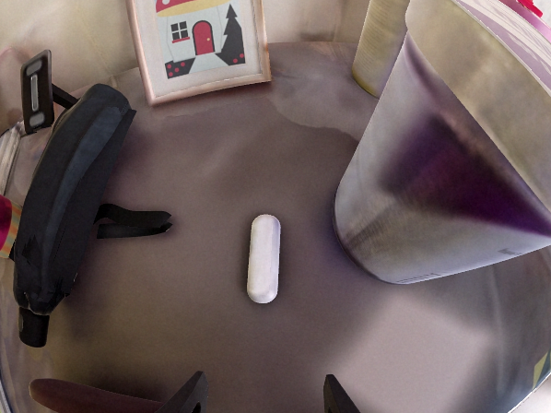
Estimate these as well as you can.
The book at pixel column 18, row 138 — depth? Answer in m.
around 0.259 m
Find the distance between the white small case at pixel column 261, row 261 and the camera. Answer in m.
around 0.179 m
How far is the black phone stand at pixel column 34, row 117 from me, looking through this camera? Answer in m.
around 0.194 m
Give me the range from the camera to the black compact umbrella at pixel column 77, row 159. Answer in m.
around 0.170 m
Does point column 265, row 201 sit beyond the 0.1 m mark from the camera? Write 1 for yes and 0 for no.
1
